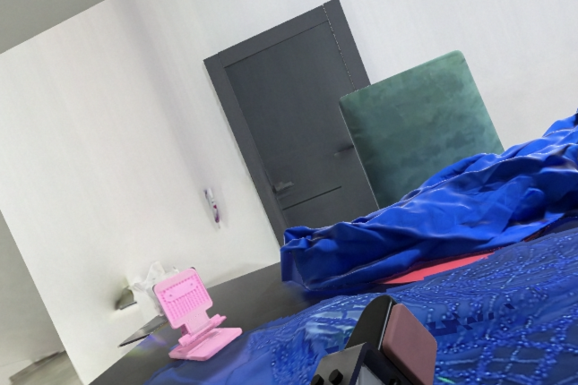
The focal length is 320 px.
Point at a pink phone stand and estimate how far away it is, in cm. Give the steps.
Position in the image: (178, 295)
Edge pixels: (159, 282), (214, 354)
Span in the image = sqrt((214 - 159)**2 + (354 - 282)**2) = 91 px
Real span ~ 13.2 cm
Depth = focal length * real span / span in the image = 320 * 13.2 / 91 = 46.4 cm
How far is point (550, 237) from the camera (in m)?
0.370
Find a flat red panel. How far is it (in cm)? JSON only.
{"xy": [418, 269], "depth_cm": 45.2}
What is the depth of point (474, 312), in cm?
26.7
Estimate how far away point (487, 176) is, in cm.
49.6
